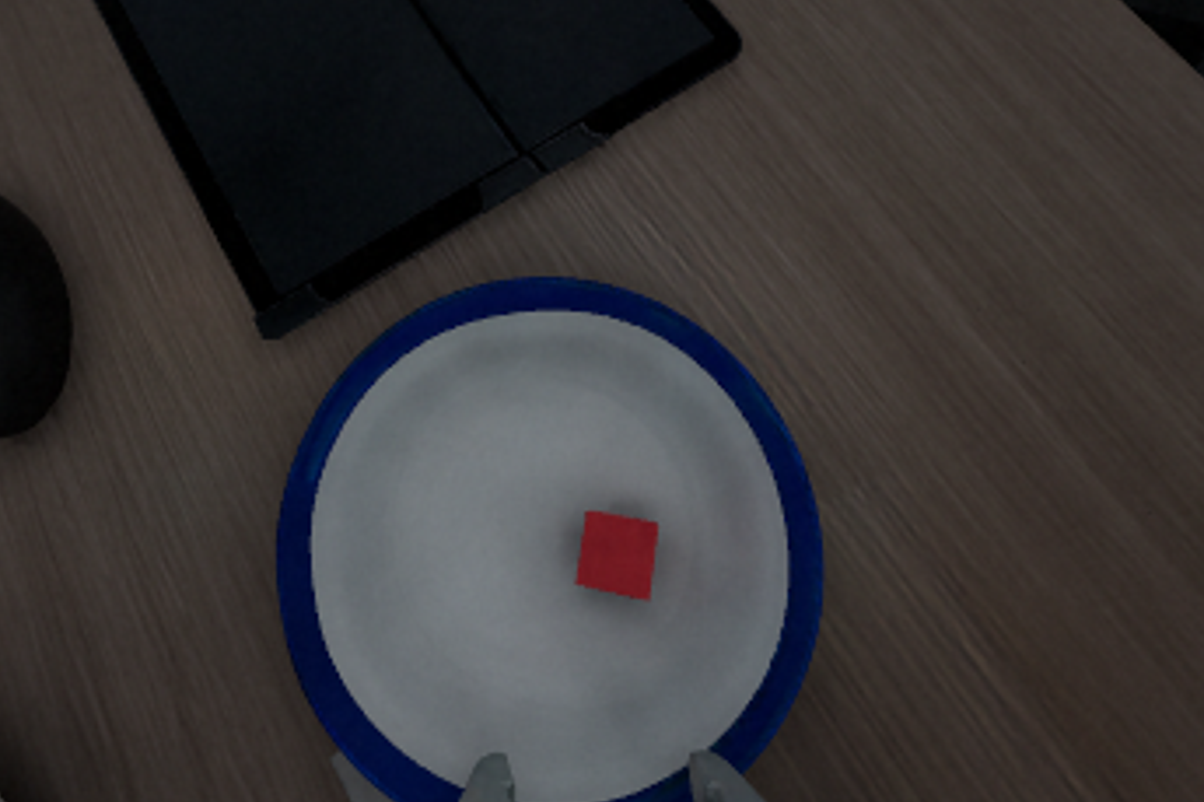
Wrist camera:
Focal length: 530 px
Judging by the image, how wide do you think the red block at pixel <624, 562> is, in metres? About 0.020 m.
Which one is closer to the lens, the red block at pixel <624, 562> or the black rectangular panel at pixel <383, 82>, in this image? The red block.
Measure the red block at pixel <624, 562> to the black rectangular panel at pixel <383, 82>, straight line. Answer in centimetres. About 19.5 cm.
